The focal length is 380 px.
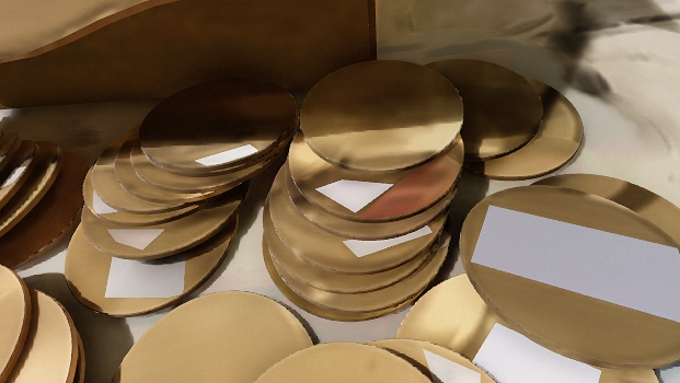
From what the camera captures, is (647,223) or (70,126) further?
(70,126)

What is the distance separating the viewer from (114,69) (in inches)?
6.31

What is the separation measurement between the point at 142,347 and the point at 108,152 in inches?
2.94

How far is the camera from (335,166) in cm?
12.0

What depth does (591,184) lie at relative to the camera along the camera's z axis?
0.12 meters

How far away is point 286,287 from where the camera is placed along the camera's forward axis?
109mm

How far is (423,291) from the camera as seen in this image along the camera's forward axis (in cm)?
10.7

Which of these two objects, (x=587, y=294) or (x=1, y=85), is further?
(x=1, y=85)

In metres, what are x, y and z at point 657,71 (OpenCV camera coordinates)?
(0.124, -0.047, 0.150)

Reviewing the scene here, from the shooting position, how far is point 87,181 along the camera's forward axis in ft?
0.44

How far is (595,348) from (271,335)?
0.243ft

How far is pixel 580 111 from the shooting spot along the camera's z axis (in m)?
0.14

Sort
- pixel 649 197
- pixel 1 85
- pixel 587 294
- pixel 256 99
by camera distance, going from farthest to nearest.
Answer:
pixel 1 85 > pixel 256 99 > pixel 649 197 > pixel 587 294

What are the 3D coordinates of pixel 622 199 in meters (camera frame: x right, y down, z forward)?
(0.084, 0.002, 0.114)

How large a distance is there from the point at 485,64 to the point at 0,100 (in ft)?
0.71

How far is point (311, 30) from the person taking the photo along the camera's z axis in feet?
0.47

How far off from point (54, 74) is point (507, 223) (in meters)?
0.19
